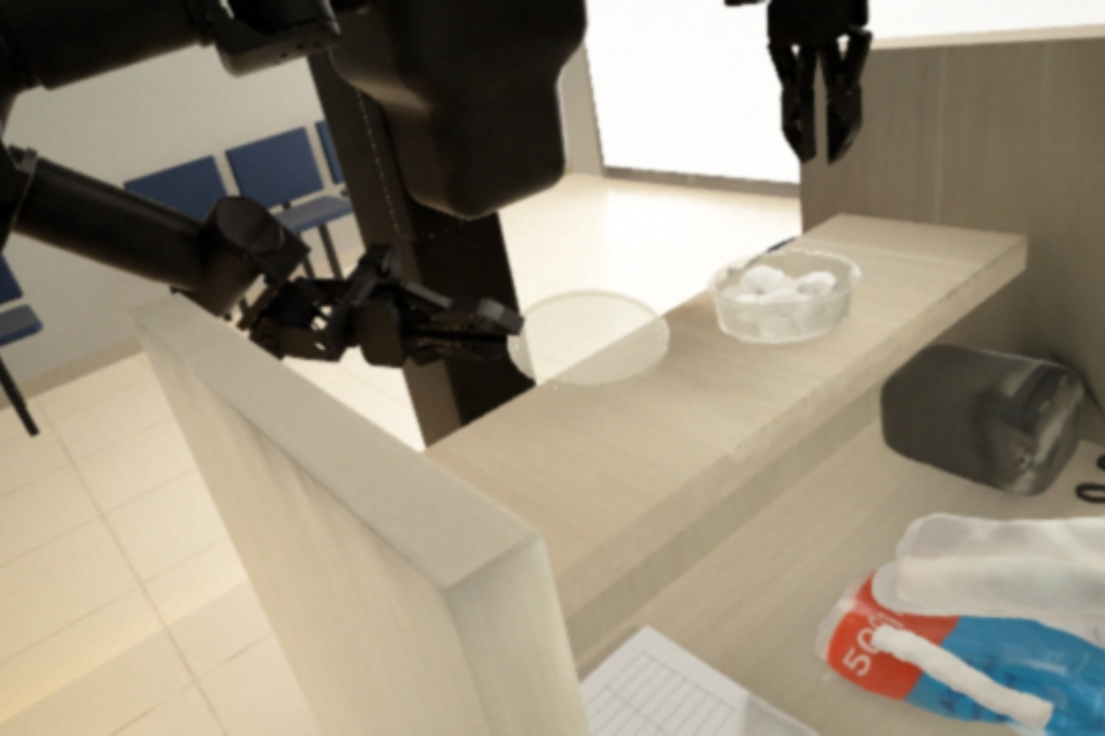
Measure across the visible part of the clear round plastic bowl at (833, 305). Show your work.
Physical span ≈ 13.8 cm
Opposite edges: (712, 297), (851, 297)
Apparent span = 851 - 712 = 139 px
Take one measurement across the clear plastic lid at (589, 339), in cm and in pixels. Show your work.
Physical span ≈ 15.7 cm
Opposite edges: (507, 339), (668, 339)
Apparent span = 668 - 507 = 161 px
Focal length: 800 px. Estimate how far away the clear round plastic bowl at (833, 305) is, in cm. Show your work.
Depth = focal length × physical span / apparent span = 800 × 13.8 / 139 = 79.4 cm
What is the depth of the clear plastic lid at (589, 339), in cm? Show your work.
Depth = focal length × physical span / apparent span = 800 × 15.7 / 161 = 78.0 cm
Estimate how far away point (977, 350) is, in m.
1.023
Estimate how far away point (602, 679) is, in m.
0.778
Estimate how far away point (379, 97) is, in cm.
93.3
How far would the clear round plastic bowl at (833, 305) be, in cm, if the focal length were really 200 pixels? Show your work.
Depth = focal length × physical span / apparent span = 200 × 13.8 / 139 = 19.9 cm
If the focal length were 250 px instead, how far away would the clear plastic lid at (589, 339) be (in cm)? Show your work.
Depth = focal length × physical span / apparent span = 250 × 15.7 / 161 = 24.4 cm
